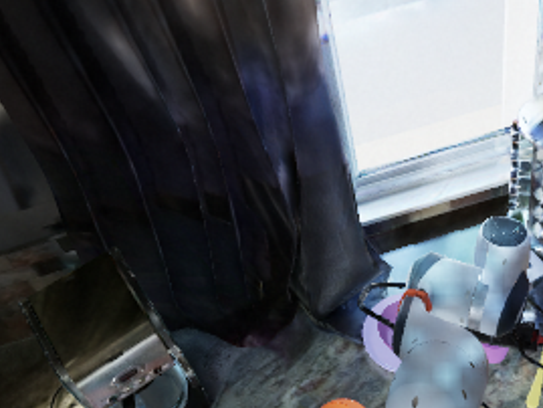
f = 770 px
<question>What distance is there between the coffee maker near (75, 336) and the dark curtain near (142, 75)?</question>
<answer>approximately 0.46 metres</answer>
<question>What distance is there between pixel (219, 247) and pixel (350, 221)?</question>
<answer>approximately 0.27 metres</answer>
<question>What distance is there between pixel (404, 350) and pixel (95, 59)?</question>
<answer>approximately 0.65 metres</answer>
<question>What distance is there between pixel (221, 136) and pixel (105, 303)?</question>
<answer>approximately 0.35 metres</answer>
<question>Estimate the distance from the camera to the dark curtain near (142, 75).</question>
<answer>approximately 1.22 metres</answer>
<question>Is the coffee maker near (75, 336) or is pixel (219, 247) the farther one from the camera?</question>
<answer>pixel (219, 247)</answer>
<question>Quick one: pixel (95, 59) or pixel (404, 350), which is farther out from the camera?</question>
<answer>pixel (95, 59)</answer>
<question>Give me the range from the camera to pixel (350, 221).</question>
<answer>approximately 1.54 metres</answer>
